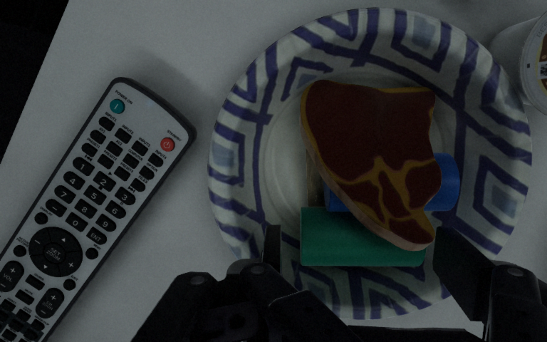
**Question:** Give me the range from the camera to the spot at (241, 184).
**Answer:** 18.1 centimeters

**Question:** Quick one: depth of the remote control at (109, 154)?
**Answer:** 18.7 centimeters

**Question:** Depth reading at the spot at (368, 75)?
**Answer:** 18.5 centimeters

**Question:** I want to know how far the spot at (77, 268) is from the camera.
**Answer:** 20.4 centimeters

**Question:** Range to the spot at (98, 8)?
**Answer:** 19.0 centimeters

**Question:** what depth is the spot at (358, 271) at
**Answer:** 19.8 centimeters

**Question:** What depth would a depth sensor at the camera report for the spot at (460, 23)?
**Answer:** 18.4 centimeters

